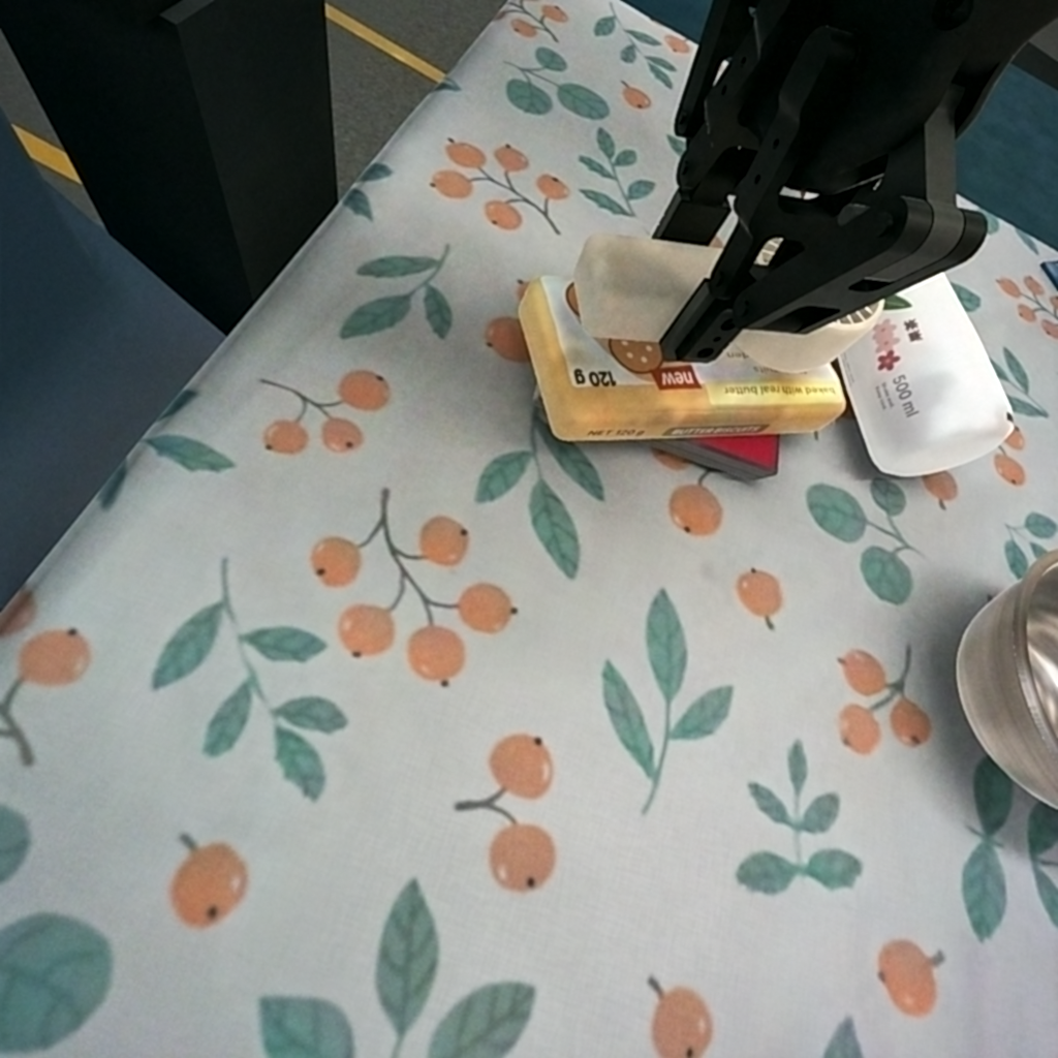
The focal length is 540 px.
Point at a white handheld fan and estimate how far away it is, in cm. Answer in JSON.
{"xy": [643, 274], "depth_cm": 20.3}
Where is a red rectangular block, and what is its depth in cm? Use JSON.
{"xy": [745, 453], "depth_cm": 26.5}
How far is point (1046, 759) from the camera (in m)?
0.213
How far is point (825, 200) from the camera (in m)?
0.166
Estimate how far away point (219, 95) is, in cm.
33.8
